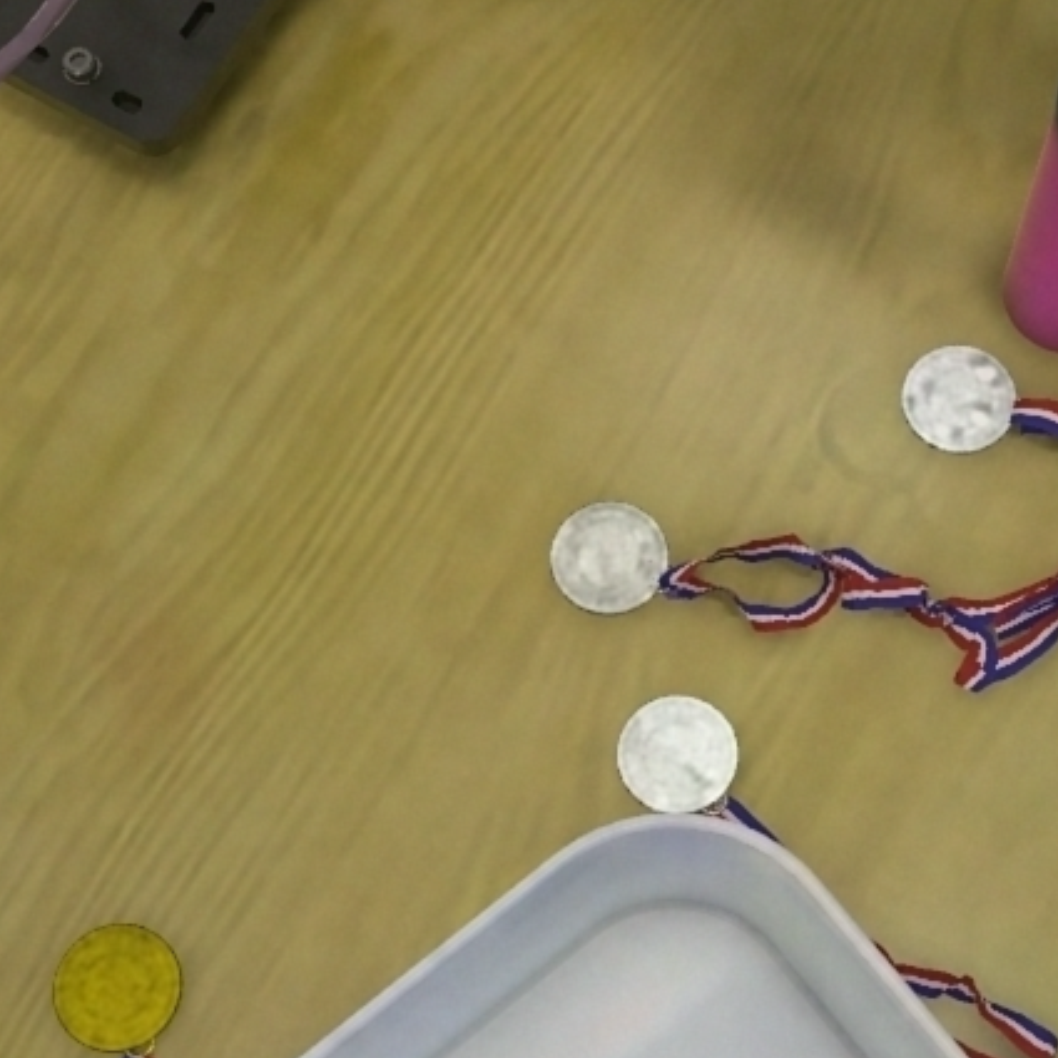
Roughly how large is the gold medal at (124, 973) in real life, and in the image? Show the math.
Physical span ≈ 3.7 cm
Opposite edges: (87, 1047), (147, 928)
Apparent span = √((147 − 87)² + (1047 − 928)²) = 133 px
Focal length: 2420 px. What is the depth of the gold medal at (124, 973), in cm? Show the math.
Depth = focal length × physical span / apparent span = 2420 × 3.7 / 133 = 67.3 cm
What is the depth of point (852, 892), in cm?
71.1
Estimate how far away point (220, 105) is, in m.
0.79
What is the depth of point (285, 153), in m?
0.78
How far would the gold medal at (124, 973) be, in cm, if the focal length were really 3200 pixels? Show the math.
Depth = focal length × physical span / apparent span = 3200 × 3.7 / 133 = 89.0 cm
